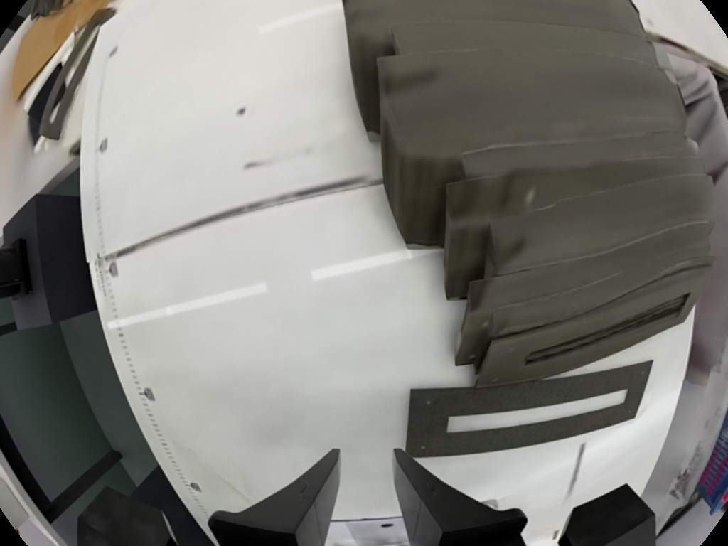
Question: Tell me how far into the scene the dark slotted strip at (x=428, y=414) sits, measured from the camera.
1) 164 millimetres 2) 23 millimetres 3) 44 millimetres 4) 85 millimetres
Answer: 1

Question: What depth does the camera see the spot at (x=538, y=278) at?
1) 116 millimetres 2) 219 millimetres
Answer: 1

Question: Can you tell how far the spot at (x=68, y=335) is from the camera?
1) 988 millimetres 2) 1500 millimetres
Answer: 1

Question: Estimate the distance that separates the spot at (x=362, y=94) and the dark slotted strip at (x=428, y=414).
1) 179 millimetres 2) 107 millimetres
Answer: 1

